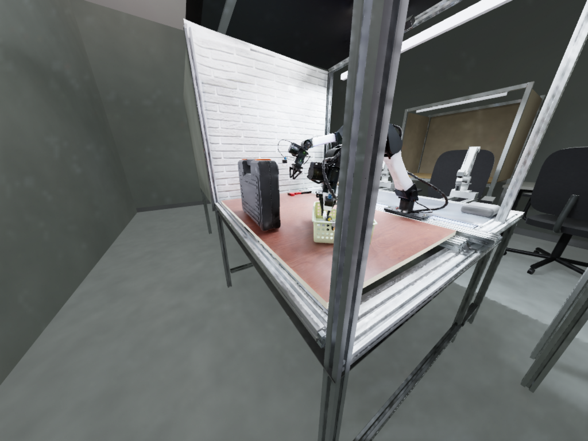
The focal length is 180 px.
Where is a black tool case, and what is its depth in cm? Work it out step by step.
Location: (265, 194)
Endpoints: (258, 159), (260, 228)
Size in the image = sqrt((260 - 258)^2 + (228 - 159)^2) = 69 px
Actual size: about 27.2 cm
Distance = focal length * actual size / size in the image = 180 * 27.2 / 69 = 71.0 cm
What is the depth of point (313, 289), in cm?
40.1
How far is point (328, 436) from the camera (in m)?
0.367
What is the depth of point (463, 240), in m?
0.671
